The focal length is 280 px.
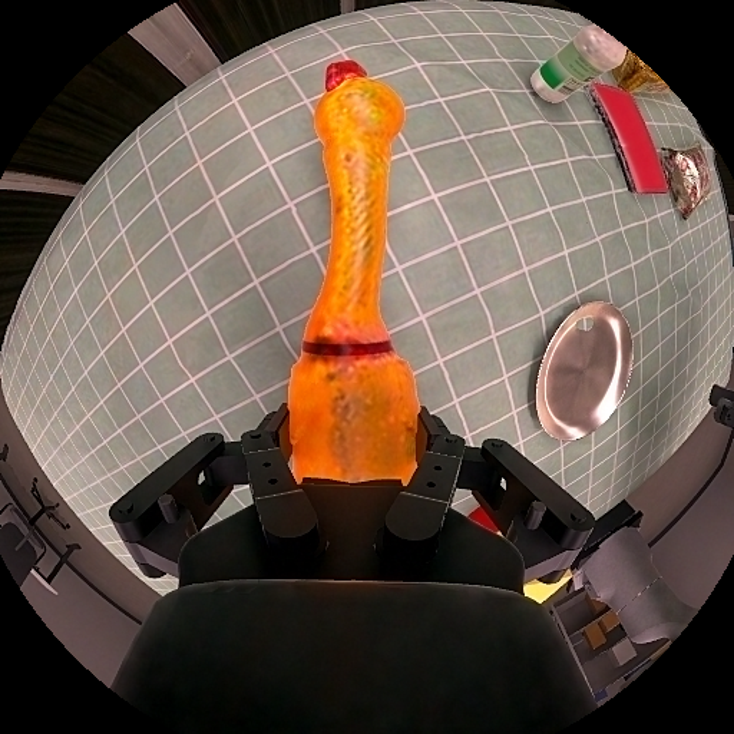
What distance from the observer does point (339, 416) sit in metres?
0.117

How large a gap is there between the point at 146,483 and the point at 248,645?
7.6cm

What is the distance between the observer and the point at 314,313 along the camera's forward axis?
125 mm

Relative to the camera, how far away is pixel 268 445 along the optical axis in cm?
9.8

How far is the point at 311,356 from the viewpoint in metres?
0.123

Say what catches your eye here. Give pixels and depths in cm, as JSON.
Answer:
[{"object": "orange rubber chicken", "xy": [339, 399], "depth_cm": 11.7}, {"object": "shallow silver dish", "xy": [565, 407], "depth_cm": 23.1}]

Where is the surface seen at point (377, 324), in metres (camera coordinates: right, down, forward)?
(0.005, -0.019, 0.126)

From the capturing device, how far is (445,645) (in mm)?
16

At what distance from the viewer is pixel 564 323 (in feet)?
0.625

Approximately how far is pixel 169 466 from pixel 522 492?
11.5 centimetres

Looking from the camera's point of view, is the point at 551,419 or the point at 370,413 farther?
the point at 551,419

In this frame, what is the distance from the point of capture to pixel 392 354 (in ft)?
0.425

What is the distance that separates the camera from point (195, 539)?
0.164ft

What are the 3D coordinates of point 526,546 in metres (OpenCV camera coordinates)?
(0.043, 0.049, 0.057)

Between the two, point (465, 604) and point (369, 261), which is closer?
point (465, 604)

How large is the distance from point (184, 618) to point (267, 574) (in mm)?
32

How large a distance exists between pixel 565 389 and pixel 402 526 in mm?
251
